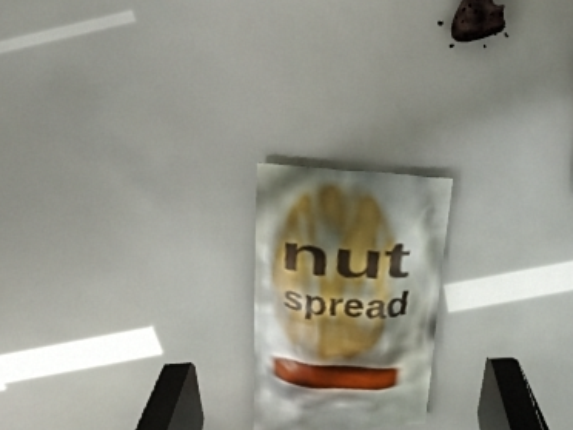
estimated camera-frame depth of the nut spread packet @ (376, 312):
15.5 centimeters
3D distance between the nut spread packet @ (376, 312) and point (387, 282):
0.9 centimeters
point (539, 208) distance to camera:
14.7 centimeters
